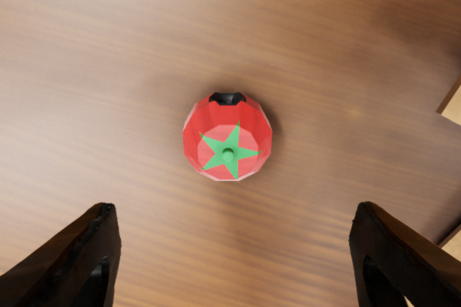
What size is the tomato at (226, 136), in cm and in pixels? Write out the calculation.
Real size ≈ 3.3 cm
Edges: (183, 136), (271, 136)
Size in pixels = 271 - 183 = 88 px
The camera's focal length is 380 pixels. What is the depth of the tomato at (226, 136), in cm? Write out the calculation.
Distance from the camera = focal length · real size / size in pixels = 380 · 3.3 / 88 = 14.2 cm
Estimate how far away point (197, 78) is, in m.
0.154
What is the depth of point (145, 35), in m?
0.145
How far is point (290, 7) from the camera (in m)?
0.141
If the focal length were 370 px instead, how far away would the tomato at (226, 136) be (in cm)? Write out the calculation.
Distance from the camera = focal length · real size / size in pixels = 370 · 3.3 / 88 = 13.9 cm
